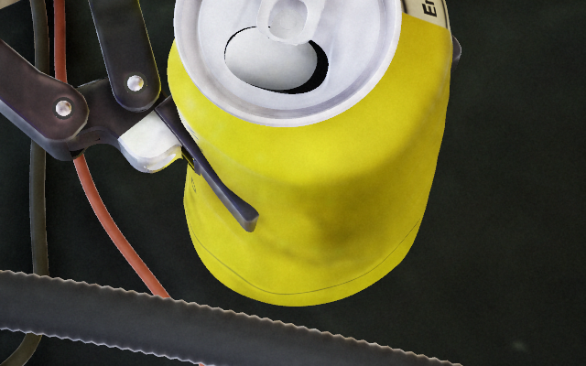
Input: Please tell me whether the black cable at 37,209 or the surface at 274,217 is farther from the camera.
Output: The black cable at 37,209.
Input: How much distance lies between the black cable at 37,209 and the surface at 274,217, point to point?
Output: Roughly 148 millimetres.
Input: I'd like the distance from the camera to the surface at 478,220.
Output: 694 millimetres or so.
